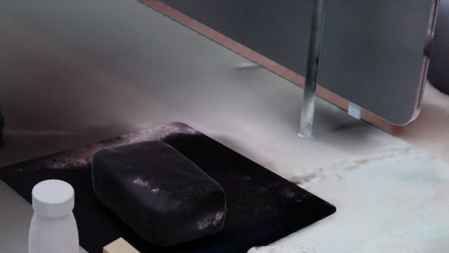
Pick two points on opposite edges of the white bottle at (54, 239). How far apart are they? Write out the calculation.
Actual size ≈ 5.7 cm
Edge pixels: (28, 239), (78, 239)
Size in pixels = 78 − 28 = 50 px
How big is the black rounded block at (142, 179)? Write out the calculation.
Actual size ≈ 17.7 cm
Edge pixels: (104, 148), (209, 234)
Size in pixels = √((209 − 104)² + (234 − 148)²) = 136 px
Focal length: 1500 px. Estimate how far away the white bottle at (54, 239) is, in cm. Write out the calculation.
Distance = focal length × actual size ÷ size in pixels = 1500 × 5.7 ÷ 50 = 171.0 cm
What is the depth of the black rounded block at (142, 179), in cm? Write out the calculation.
Distance = focal length × actual size ÷ size in pixels = 1500 × 17.7 ÷ 136 = 195.2 cm
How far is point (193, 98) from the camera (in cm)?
214.8
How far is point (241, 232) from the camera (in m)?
1.91
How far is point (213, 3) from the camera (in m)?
2.24
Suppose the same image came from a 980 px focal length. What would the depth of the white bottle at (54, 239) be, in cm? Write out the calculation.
Distance = focal length × actual size ÷ size in pixels = 980 × 5.7 ÷ 50 = 111.7 cm
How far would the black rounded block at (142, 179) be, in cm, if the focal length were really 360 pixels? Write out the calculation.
Distance = focal length × actual size ÷ size in pixels = 360 × 17.7 ÷ 136 = 46.9 cm
